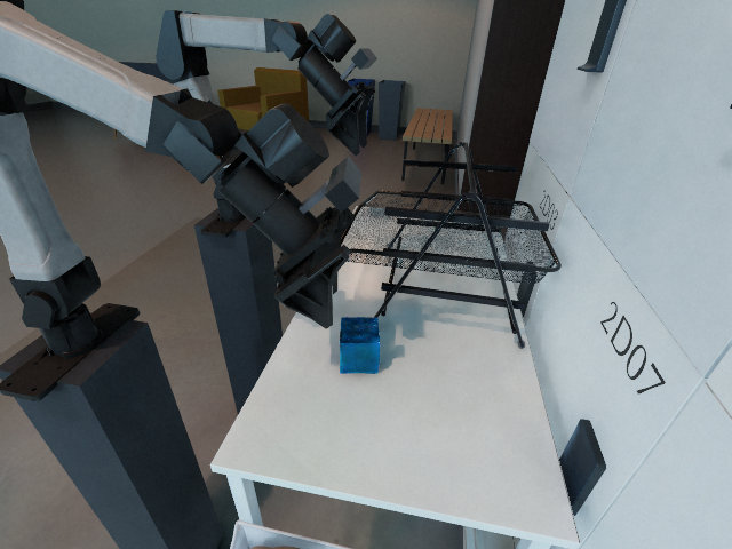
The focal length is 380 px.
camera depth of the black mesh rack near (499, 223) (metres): 0.512
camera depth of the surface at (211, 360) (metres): 1.588
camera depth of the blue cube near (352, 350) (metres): 0.528
